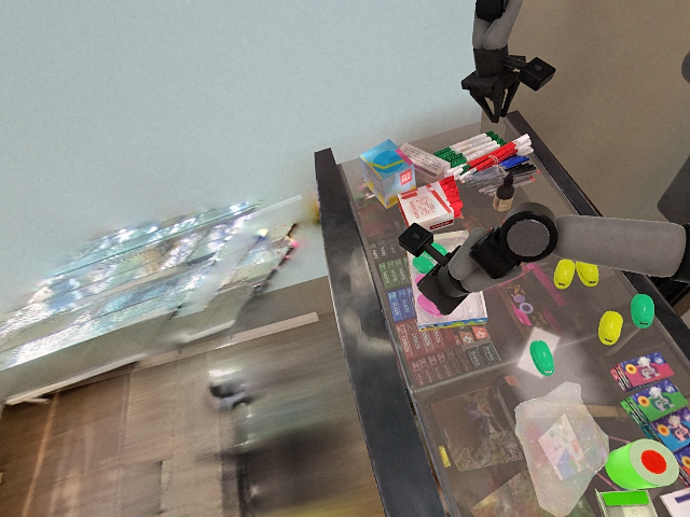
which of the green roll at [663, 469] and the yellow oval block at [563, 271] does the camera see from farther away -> The yellow oval block
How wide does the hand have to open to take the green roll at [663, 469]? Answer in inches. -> Approximately 2.3 inches
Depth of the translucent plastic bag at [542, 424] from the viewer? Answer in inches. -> Approximately 23.1 inches
